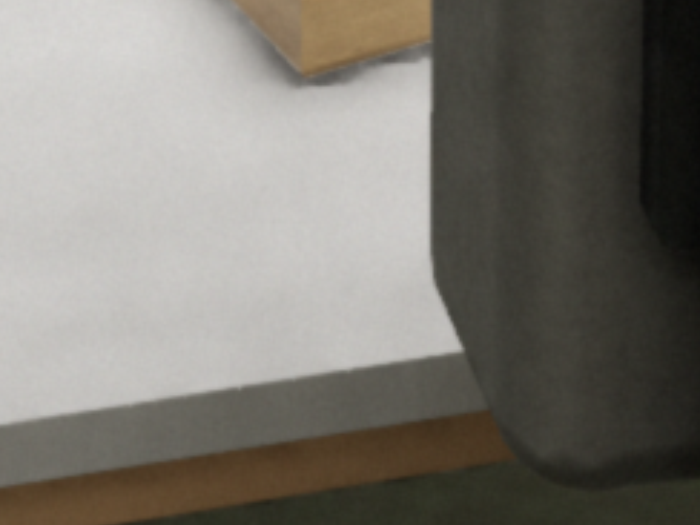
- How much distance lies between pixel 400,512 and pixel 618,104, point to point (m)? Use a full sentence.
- Pixel 400,512 and pixel 618,104 are 1.26 meters apart.
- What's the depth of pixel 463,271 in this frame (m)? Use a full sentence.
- The depth of pixel 463,271 is 1.73 meters.
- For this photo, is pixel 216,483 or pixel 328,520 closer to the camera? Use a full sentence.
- Of the two, pixel 216,483 and pixel 328,520, the one nearest the camera is pixel 216,483.
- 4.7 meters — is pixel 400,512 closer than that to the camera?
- Yes.
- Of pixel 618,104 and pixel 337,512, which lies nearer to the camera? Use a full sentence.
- In the comparison between pixel 618,104 and pixel 337,512, the closer to the camera is pixel 618,104.
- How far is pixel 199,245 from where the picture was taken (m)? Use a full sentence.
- The z-distance from the camera to pixel 199,245 is 2.00 meters.
